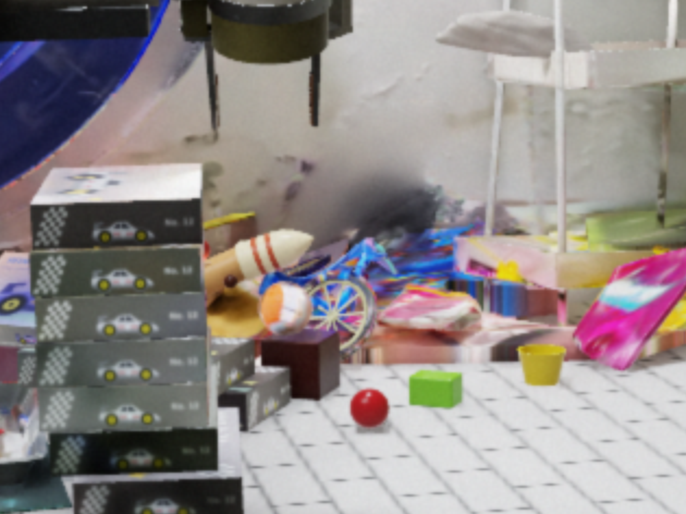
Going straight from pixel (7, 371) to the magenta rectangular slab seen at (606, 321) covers 2ft.
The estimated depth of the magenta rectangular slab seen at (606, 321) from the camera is 7ft.
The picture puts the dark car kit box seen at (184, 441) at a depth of 6ft.
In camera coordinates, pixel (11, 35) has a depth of 4ft.
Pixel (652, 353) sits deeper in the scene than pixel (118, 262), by 2ft.
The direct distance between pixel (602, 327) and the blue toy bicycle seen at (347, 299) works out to 1ft.
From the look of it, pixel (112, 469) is 6ft from the camera.
